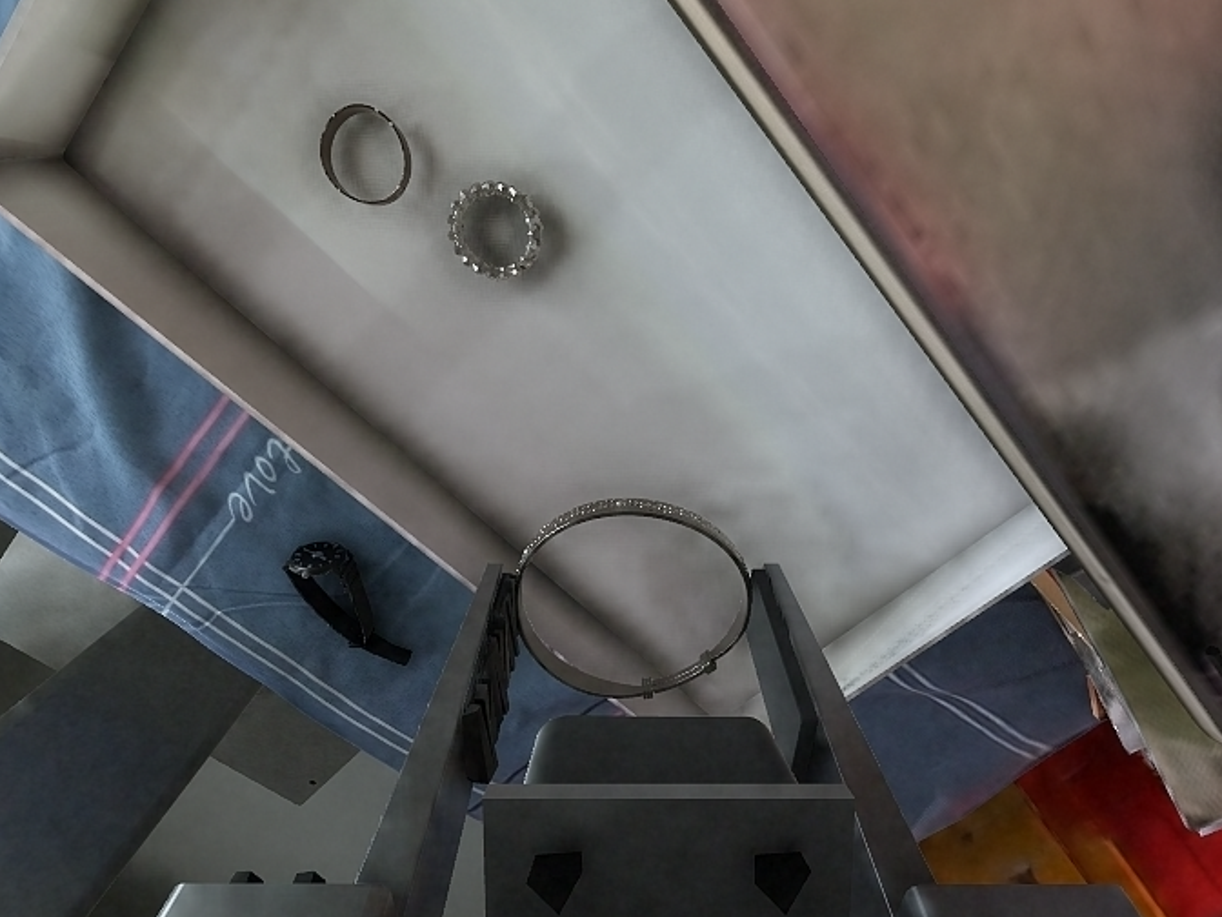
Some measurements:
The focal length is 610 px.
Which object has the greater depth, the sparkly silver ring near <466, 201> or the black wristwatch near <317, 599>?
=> the black wristwatch
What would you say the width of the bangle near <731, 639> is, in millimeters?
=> about 60 millimeters
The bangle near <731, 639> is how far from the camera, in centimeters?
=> about 16 centimeters
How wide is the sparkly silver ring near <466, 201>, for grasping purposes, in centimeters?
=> about 2 centimeters
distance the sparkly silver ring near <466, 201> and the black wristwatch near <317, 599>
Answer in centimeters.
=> about 35 centimeters
